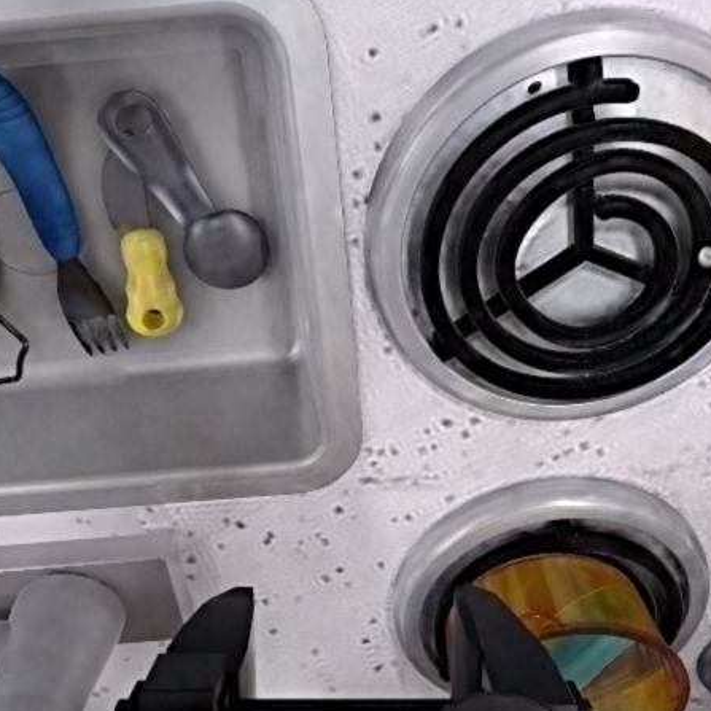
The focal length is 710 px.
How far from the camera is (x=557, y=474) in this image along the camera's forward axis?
28.1cm

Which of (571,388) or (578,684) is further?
(578,684)

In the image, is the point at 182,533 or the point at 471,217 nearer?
the point at 471,217

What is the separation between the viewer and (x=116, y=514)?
0.28m

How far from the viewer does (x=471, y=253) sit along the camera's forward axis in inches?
8.34

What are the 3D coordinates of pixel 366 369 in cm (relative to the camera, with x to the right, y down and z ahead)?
(0.4, 0.5, 25.4)

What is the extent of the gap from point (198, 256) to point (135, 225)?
27mm

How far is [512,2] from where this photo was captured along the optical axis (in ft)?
0.64

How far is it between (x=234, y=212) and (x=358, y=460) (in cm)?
11.1

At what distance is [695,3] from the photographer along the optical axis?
19.6 cm

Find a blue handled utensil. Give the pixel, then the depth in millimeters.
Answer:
(48, 196), 279 millimeters

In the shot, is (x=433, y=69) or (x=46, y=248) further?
(x=46, y=248)

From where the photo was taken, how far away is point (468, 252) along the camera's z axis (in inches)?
8.34

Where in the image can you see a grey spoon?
(153, 156)

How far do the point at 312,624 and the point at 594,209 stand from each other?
0.712 feet

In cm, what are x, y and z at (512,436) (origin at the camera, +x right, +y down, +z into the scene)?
(5.9, 3.1, 27.1)

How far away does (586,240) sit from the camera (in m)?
0.22

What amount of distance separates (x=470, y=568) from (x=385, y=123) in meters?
0.18

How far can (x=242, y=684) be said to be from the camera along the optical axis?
6.05 inches
